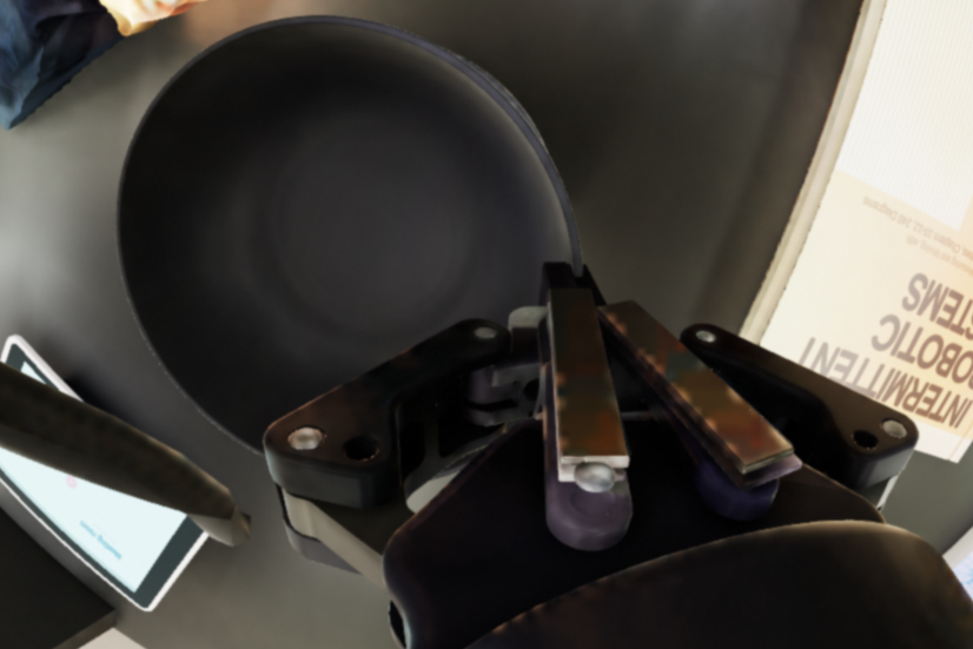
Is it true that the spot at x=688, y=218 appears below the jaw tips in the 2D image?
No.

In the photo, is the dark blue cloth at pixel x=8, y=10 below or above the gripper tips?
In the photo, the dark blue cloth at pixel x=8, y=10 is above the gripper tips.

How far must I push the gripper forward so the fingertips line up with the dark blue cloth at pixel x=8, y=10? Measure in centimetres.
Around 10.5 centimetres forward.

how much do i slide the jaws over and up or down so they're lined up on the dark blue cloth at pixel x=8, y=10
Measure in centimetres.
Adjust 28.3 centimetres to the left and 13.1 centimetres up.

